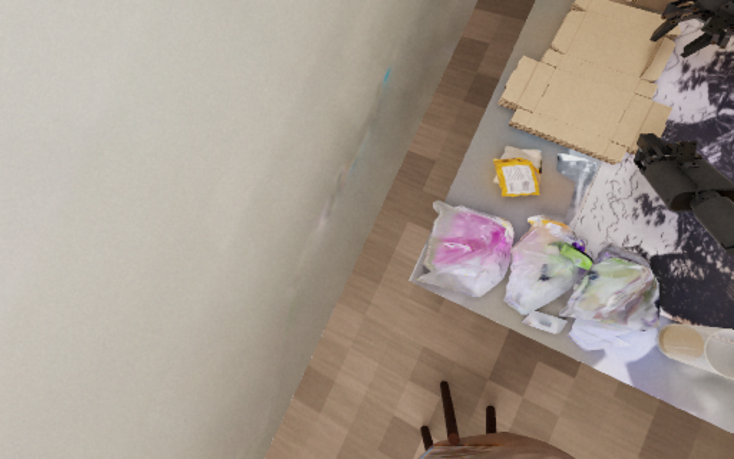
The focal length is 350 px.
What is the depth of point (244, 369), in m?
0.978
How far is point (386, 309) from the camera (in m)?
1.577
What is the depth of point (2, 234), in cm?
33.5
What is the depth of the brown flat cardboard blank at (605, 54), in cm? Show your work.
True size: about 36.7 cm
Opposite edges: (572, 143), (624, 4)
Size in the image = sqrt((624 - 572)^2 + (143 - 4)^2) = 148 px
Distance from the camera = focal length * true size / size in the image = 350 * 36.7 / 148 = 86.8 cm
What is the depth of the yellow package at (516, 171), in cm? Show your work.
True size: about 8.6 cm
Opposite edges: (516, 157), (518, 195)
Size in the image = sqrt((518 - 516)^2 + (195 - 157)^2) = 38 px
Distance from the camera = focal length * true size / size in the image = 350 * 8.6 / 38 = 79.2 cm
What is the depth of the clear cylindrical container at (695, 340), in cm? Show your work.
True size: about 7.2 cm
Opposite edges: (693, 365), (697, 325)
Size in the image = sqrt((697 - 693)^2 + (365 - 325)^2) = 40 px
Distance from the camera = focal length * true size / size in the image = 350 * 7.2 / 40 = 63.0 cm
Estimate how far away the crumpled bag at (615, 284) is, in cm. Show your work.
True size: about 16.8 cm
Opposite edges: (607, 325), (623, 249)
Size in the image = sqrt((623 - 607)^2 + (325 - 249)^2) = 78 px
Distance from the camera = focal length * true size / size in the image = 350 * 16.8 / 78 = 75.4 cm
